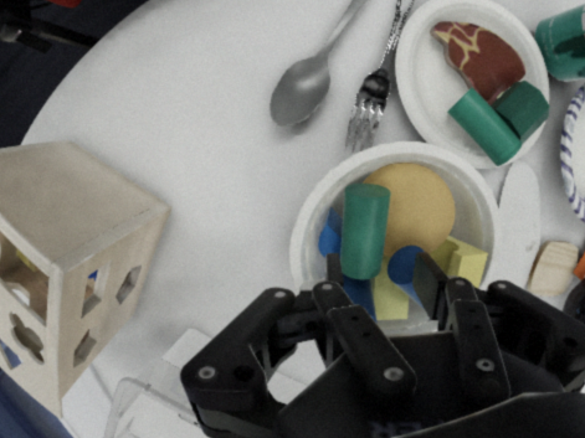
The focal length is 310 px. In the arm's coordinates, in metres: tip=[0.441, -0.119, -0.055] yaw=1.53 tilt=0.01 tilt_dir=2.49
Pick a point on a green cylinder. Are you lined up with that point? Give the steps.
Green cylinder: at (359, 240)
Going straight down, the gripper lands at: (367, 247)
Gap right in the picture: about -0.005 m
Gap up in the picture: about 0.005 m
Picture right, in the arm's axes = (cos(yaw), sin(yaw)) = (cos(1.53), sin(1.53)) = (0.041, 0.999)
Picture up, in the arm's axes = (-sin(yaw), cos(yaw)) = (-0.999, 0.041)
Move = gap right * picture right + gap up * picture up = -0.005 * (0.041, 0.999) + 0.005 * (-0.999, 0.041) = (-0.005, -0.005) m
Target = tip + move = (0.441, -0.119) + (-0.005, -0.005) = (0.436, -0.124) m
Length of the move = sqrt((-0.005)^2 + (-0.005)^2) = 0.007 m
Lined up (within 0.02 m)? 0.007 < 0.02, so yes
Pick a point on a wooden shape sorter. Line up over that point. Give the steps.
Wooden shape sorter: at (88, 200)
Going straight down, the gripper lands at: (367, 247)
Gap right in the picture: about -0.196 m
Gap up in the picture: about 0.035 m
Picture right, in the arm's axes = (cos(yaw), sin(yaw)) = (cos(1.53), sin(1.53)) = (0.041, 0.999)
Picture up, in the arm's axes = (-sin(yaw), cos(yaw)) = (-0.999, 0.041)
Move = gap right * picture right + gap up * picture up = -0.196 * (0.041, 0.999) + 0.035 * (-0.999, 0.041) = (-0.043, -0.194) m
Target = tip + move = (0.441, -0.119) + (-0.043, -0.194) = (0.398, -0.313) m
Length of the move = sqrt((-0.043)^2 + (-0.194)^2) = 0.199 m
Already lined up (within 0.02 m)? 0.199 >= 0.02, so no
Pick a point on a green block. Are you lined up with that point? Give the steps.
Green block: at (530, 114)
Going straight down, the gripper lands at: (367, 247)
Gap right in the picture: about 0.133 m
Gap up in the picture: about 0.097 m
Picture right, in the arm's axes = (cos(yaw), sin(yaw)) = (cos(1.53), sin(1.53)) = (0.041, 0.999)
Picture up, in the arm's axes = (-sin(yaw), cos(yaw)) = (-0.999, 0.041)
Move = gap right * picture right + gap up * picture up = 0.133 * (0.041, 0.999) + 0.097 * (-0.999, 0.041) = (-0.091, 0.137) m
Target = tip + move = (0.441, -0.119) + (-0.091, 0.137) = (0.350, 0.018) m
Length of the move = sqrt((-0.091)^2 + 0.137^2) = 0.164 m
Lined up (within 0.02 m)? 0.164 >= 0.02, so no
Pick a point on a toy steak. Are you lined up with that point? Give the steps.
Toy steak: at (497, 61)
Going straight down, the gripper lands at: (367, 247)
Gap right in the picture: about 0.118 m
Gap up in the picture: about 0.142 m
Picture right, in the arm's axes = (cos(yaw), sin(yaw)) = (cos(1.53), sin(1.53)) = (0.041, 0.999)
Picture up, in the arm's axes = (-sin(yaw), cos(yaw)) = (-0.999, 0.041)
Move = gap right * picture right + gap up * picture up = 0.118 * (0.041, 0.999) + 0.142 * (-0.999, 0.041) = (-0.137, 0.124) m
Target = tip + move = (0.441, -0.119) + (-0.137, 0.124) = (0.304, 0.005) m
Length of the move = sqrt((-0.137)^2 + 0.124^2) = 0.185 m
Lined up (within 0.02 m)? 0.185 >= 0.02, so no
